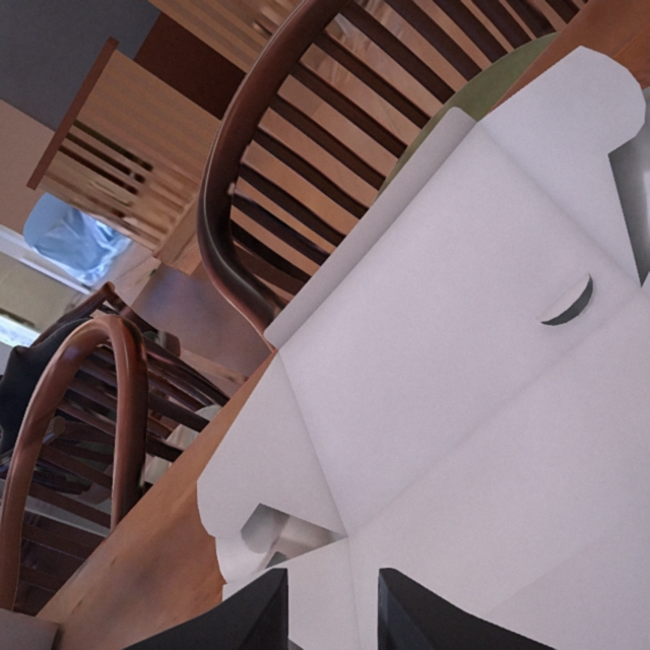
| in-plane offset from the gripper axis to the spot at pixel column 438, row 245 | 5 cm right, 5 cm up |
| L/R offset from the fingertips to the spot at pixel column 500, row 598 | 5 cm right |
| Wrist-cam up/down from the gripper axis toward the spot at pixel column 341, row 313 | Up |
| end effector approach distance the spot at pixel column 438, row 245 | 20 cm |
